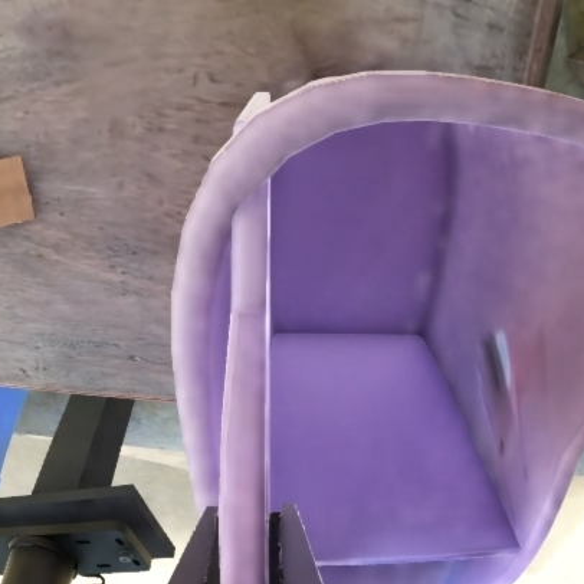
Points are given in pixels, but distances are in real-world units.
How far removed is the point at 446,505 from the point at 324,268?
5.29 inches

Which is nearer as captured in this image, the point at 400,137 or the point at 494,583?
the point at 494,583

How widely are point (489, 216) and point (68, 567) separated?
1.378ft

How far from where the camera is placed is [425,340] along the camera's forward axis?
0.947 ft

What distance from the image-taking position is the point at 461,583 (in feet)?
0.64

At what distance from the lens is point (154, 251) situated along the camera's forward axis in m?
0.28

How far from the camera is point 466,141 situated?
21.6cm

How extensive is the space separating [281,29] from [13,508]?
1.446ft

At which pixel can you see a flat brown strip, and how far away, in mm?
(0, 180), 252 mm

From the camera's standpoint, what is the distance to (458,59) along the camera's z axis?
0.775 feet

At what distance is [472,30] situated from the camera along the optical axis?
0.749 ft

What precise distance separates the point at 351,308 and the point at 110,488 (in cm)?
26.7

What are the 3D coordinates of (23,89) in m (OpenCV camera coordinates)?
(-0.137, -0.111, 0.232)

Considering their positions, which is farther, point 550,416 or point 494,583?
point 494,583

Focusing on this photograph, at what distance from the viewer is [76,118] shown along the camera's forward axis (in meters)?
0.24

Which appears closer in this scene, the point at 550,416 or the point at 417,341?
the point at 550,416

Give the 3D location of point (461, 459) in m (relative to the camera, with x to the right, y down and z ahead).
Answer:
(0.078, 0.074, 0.215)

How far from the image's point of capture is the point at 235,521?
0.225 feet
